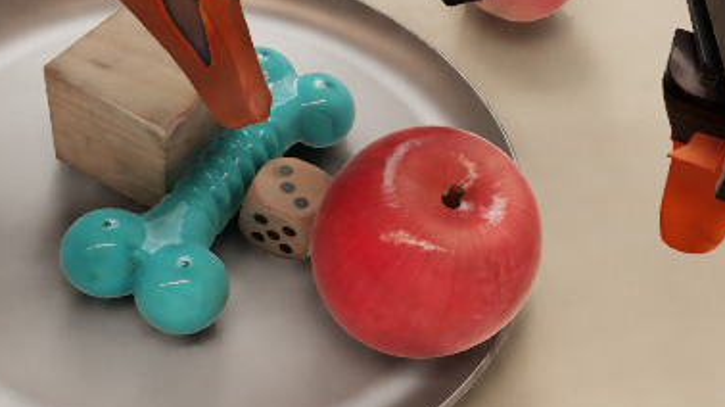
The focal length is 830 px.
For a 30 millimeters opening, is the red toy apple narrow enough? Return a boolean. -> False
